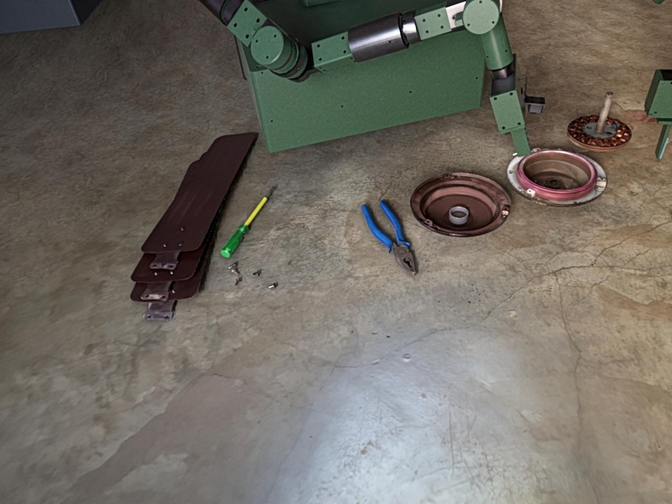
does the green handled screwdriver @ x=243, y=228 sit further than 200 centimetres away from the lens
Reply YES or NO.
NO.

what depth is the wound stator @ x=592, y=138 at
Around 115.6 centimetres.

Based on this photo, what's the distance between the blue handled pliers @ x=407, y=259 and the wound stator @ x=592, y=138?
Around 52.5 centimetres.

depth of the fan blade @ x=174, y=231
Around 108.3 centimetres.

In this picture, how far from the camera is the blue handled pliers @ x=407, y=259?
Around 98.7 centimetres.

